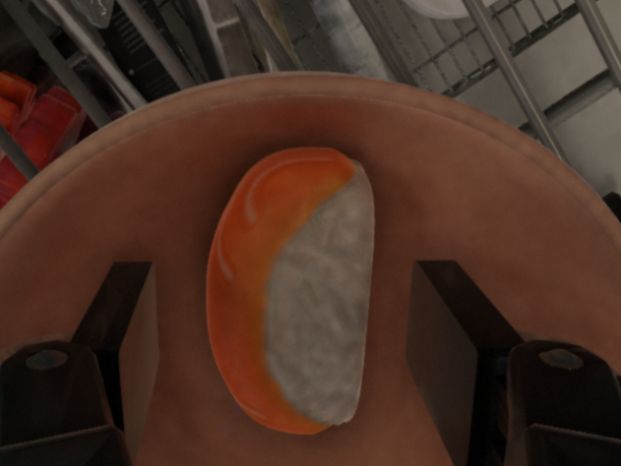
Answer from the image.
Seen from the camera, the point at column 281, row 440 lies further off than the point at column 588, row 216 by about 6.5 centimeters.
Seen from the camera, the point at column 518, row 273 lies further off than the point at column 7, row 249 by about 3.6 centimeters.
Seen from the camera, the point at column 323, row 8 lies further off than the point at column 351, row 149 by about 51.4 centimeters.
